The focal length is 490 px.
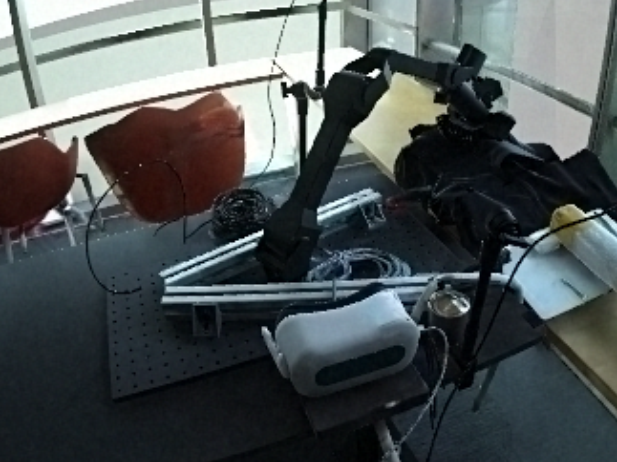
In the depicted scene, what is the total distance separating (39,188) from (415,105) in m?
1.527

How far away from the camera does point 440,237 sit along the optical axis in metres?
0.912

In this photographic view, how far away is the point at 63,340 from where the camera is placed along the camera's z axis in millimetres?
749

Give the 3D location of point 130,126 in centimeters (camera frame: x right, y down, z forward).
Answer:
(-66.0, -37.3, 169.0)

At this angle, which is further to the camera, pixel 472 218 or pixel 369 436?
pixel 369 436

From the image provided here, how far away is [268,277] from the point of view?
2.607ft

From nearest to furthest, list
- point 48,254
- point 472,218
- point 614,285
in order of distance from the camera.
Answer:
point 614,285
point 472,218
point 48,254

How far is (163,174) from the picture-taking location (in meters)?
1.845

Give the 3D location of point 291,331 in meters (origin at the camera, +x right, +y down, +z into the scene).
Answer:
(-0.023, 0.124, 0.597)

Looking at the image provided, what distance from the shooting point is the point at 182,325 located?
2.460ft

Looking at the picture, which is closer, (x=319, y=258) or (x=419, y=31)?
(x=319, y=258)

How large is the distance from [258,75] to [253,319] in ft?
5.451

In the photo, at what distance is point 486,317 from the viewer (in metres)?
0.719

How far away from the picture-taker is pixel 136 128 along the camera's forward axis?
1.699 meters

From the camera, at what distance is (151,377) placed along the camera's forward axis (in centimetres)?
66.3

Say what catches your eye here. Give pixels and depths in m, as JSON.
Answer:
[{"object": "white rectangular slab", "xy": [545, 289], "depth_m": 0.777}, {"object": "chair", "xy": [23, 176], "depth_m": 1.733}, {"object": "headset", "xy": [375, 321], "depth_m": 0.591}]

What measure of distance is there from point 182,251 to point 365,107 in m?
0.454

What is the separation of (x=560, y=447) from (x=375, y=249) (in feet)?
3.047
